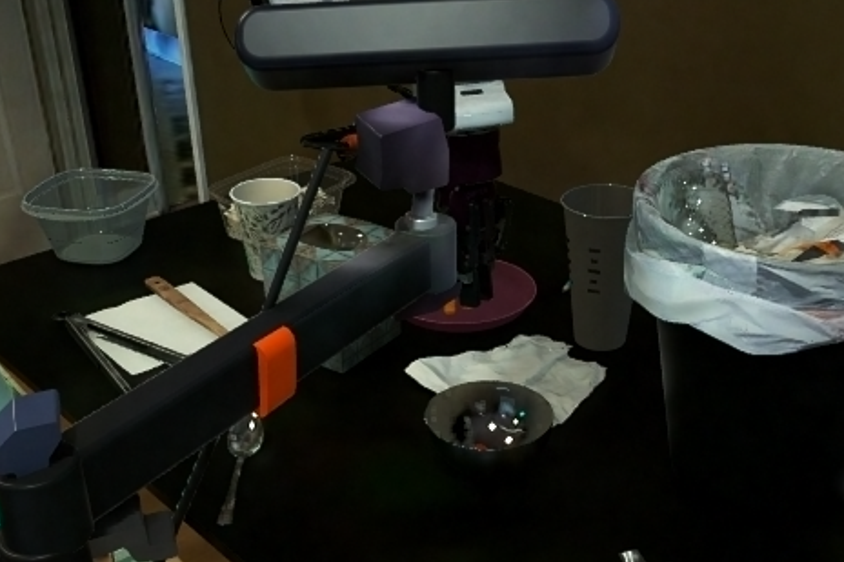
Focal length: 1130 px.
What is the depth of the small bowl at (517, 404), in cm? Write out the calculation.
Actual span ≈ 11.7 cm
Edges: (426, 429), (552, 429)
Apparent span = 552 - 426 = 126 px
Distance = focal length × actual span / apparent span = 1130 × 11.7 / 126 = 104.9 cm
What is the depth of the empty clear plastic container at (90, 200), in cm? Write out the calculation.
Actual span ≈ 14.5 cm
Edges: (34, 216), (145, 216)
Apparent span = 145 - 34 = 111 px
Distance = focal length × actual span / apparent span = 1130 × 14.5 / 111 = 147.6 cm
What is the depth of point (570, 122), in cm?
162.8
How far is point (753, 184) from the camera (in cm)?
106.9
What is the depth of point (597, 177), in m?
1.624
